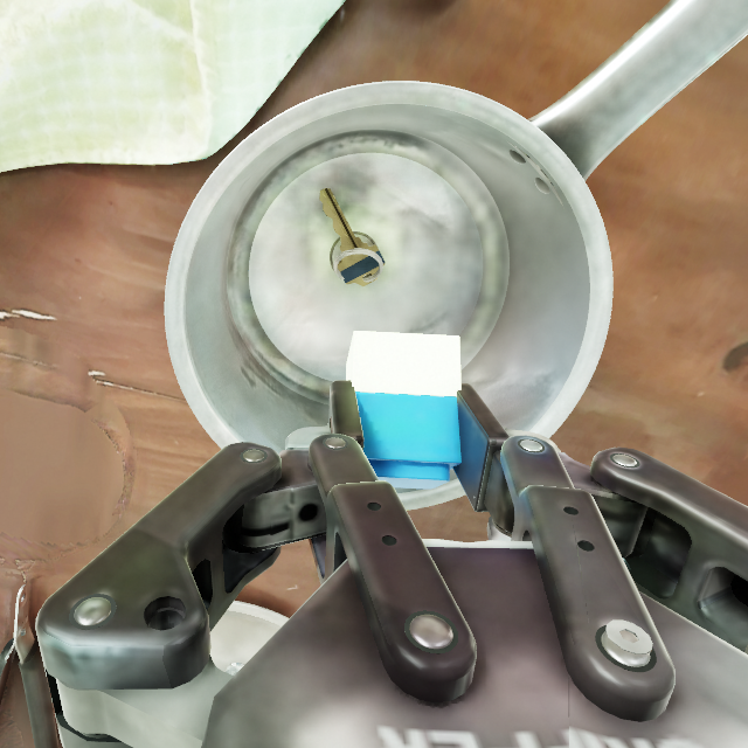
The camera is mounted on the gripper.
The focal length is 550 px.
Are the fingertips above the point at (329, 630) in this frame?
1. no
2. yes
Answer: 2
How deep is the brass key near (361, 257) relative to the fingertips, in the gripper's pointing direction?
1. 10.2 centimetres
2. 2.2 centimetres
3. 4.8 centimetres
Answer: 1
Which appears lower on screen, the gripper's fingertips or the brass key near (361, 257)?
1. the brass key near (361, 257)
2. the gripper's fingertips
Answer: 2
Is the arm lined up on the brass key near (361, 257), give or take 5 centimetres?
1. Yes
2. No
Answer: 1
